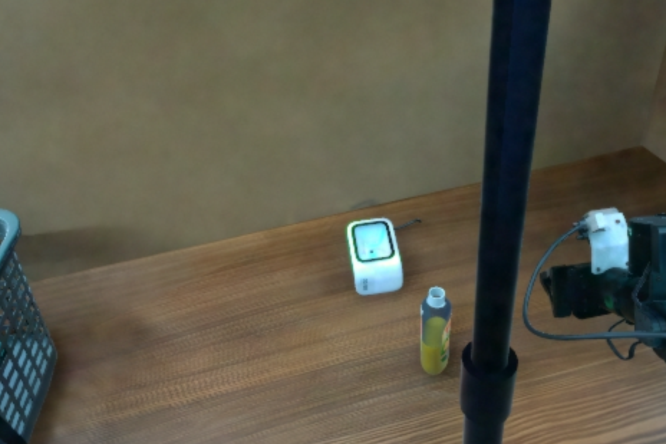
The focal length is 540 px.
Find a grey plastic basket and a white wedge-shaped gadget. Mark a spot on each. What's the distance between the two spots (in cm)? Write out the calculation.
Grey plastic basket: pixel (10, 400), depth: about 75.1 cm
White wedge-shaped gadget: pixel (372, 270), depth: about 98.6 cm
Offset in the image plane: about 52.7 cm
Depth offset = 98.6 - 75.1 = 23.5 cm
Distance = sqrt(offset in the image plane^2 + depth offset^2) = sqrt(52.7^2 + 23.5^2) = 57.7 cm
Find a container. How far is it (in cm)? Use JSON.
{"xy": [438, 335], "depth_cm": 80.5}
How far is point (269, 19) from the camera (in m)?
0.931
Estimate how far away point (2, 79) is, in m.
0.871
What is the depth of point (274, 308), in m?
1.001
